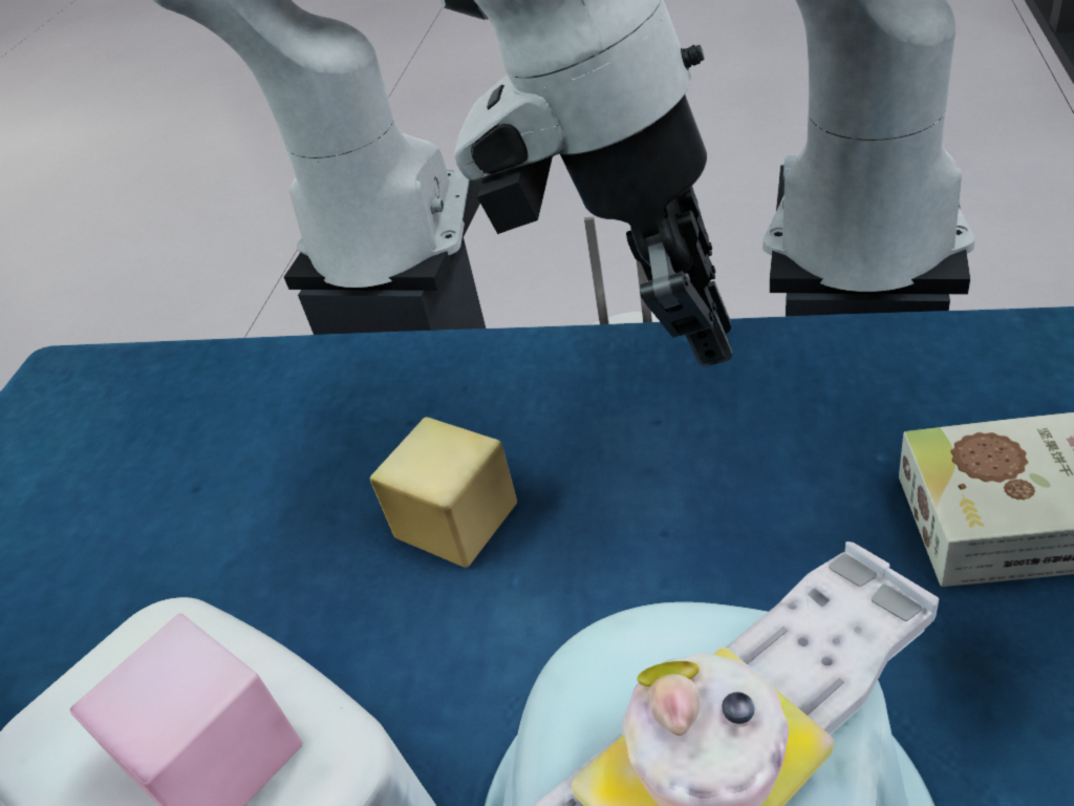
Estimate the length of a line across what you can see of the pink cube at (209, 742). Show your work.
Real span ≈ 9.6 cm
Opposite edges: (129, 656), (256, 793)
Span in pixels = √((256 − 129)² + (793 − 656)²) = 187 px
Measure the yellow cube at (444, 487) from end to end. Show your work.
Real span ≈ 10.4 cm
Opposite edges: (404, 541), (485, 435)
Span in pixels = √((485 − 404)² + (541 − 435)²) = 133 px
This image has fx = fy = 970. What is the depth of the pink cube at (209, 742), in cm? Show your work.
Distance from the camera = focal length × real span ÷ span in pixels = 970 × 9.6 ÷ 187 = 49.8 cm
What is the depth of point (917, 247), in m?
0.848
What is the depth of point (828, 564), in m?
0.531
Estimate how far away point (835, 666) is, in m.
0.485
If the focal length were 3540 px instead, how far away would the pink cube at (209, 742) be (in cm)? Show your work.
Distance from the camera = focal length × real span ÷ span in pixels = 3540 × 9.6 ÷ 187 = 181.7 cm
